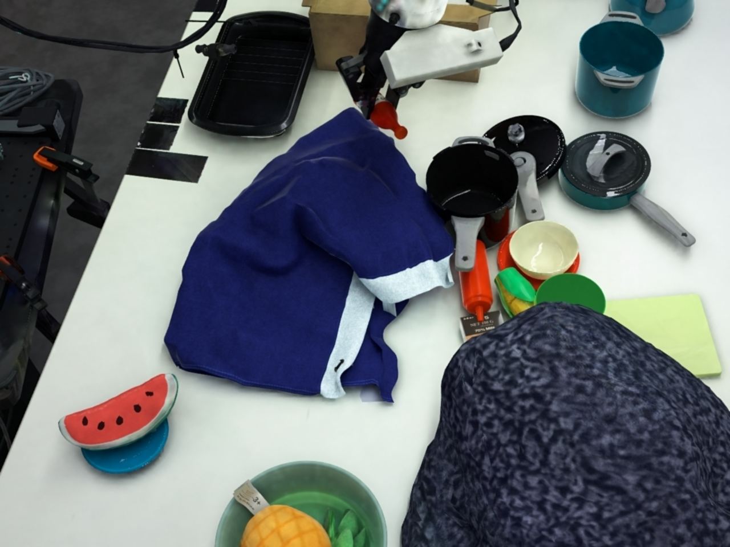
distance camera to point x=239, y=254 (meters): 1.25
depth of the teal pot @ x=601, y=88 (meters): 1.36
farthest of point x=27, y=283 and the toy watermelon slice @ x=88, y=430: point x=27, y=283
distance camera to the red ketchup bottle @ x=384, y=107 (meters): 1.27
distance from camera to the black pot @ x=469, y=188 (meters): 1.34
